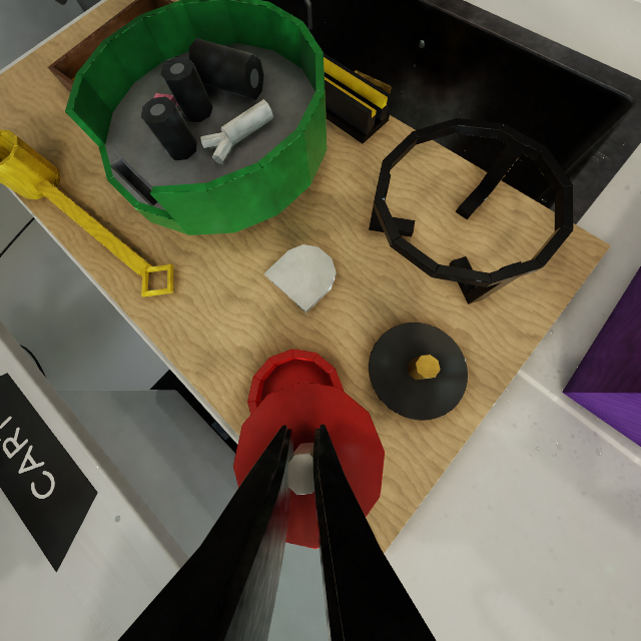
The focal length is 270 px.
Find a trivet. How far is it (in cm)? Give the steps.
Location: (484, 283)
Edges: (398, 144), (550, 258)
Apparent size = √((550 - 398)² + (258 - 144)²) = 190 px
True size ≈ 11.2 cm
Depth = focal length × true size / apparent size = 270 × 11.2 / 190 = 15.9 cm
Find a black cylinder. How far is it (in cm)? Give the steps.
Location: (176, 71)
Edges: (174, 97), (202, 81)
Apparent size = √((202 - 174)² + (97 - 81)²) = 32 px
True size ≈ 2.1 cm
Depth = focal length × true size / apparent size = 270 × 2.1 / 32 = 17.7 cm
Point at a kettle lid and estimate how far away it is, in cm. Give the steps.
Location: (433, 386)
Edges: (368, 371), (467, 371)
Apparent size = 467 - 368 = 99 px
True size ≈ 6.2 cm
Depth = focal length × true size / apparent size = 270 × 6.2 / 99 = 16.9 cm
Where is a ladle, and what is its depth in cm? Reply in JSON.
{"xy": [22, 162], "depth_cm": 21.2}
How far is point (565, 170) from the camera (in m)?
0.310
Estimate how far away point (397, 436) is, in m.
0.170
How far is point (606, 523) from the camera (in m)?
0.163
